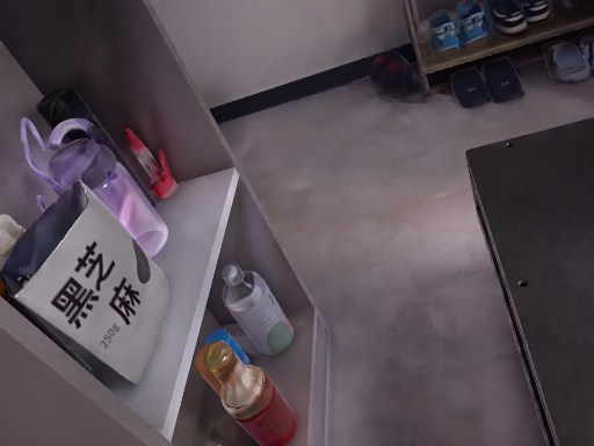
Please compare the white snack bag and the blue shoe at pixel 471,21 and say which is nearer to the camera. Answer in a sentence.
The white snack bag is the nearer one.
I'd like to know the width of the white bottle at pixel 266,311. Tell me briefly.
Something like 3.2 inches.
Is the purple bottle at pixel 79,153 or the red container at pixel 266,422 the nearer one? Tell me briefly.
Looks like the purple bottle.
